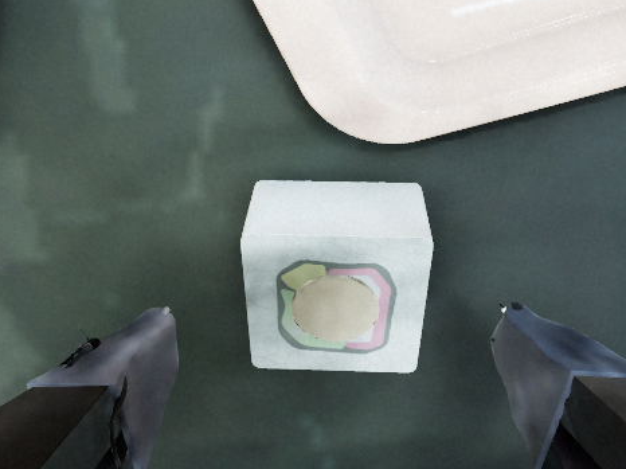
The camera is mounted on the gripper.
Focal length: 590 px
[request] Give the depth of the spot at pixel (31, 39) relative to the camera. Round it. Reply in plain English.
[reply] From the viewpoint of this photo, the spot at pixel (31, 39) is 4in away.
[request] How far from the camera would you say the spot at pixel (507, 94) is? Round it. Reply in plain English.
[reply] Along the camera's viewing axis, the spot at pixel (507, 94) is 4in out.
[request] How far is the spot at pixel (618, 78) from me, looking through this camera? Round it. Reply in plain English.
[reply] The range from the camera to the spot at pixel (618, 78) is 4in.
